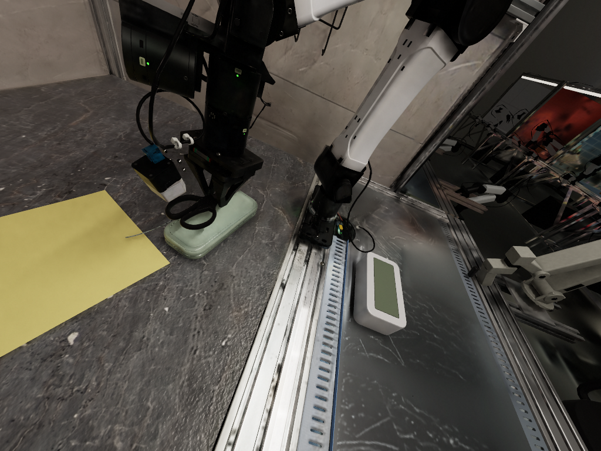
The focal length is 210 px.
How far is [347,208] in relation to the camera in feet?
1.90

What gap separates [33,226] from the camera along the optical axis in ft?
0.97

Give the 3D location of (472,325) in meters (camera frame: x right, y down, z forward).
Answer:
(0.372, 0.217, 0.444)

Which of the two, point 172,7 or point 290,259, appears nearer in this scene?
point 172,7

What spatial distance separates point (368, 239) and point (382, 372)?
0.930ft

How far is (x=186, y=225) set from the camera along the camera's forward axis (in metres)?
0.29

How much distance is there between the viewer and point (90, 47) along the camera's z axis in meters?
0.60

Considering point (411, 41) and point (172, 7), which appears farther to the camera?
point (411, 41)

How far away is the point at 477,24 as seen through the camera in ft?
0.77

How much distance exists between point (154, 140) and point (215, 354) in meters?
0.26

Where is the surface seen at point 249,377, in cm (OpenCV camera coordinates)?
(-6.7, 20.1, 27.1)

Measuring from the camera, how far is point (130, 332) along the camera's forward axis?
0.833ft

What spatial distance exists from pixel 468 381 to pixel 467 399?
0.03 metres

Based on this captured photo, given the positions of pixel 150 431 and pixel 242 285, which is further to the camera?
pixel 242 285

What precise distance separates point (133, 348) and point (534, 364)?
0.73 meters

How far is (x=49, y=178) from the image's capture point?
352mm

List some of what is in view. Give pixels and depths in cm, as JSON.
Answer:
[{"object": "black scissors", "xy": [199, 207], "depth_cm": 32.3}]

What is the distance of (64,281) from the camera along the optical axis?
0.870ft
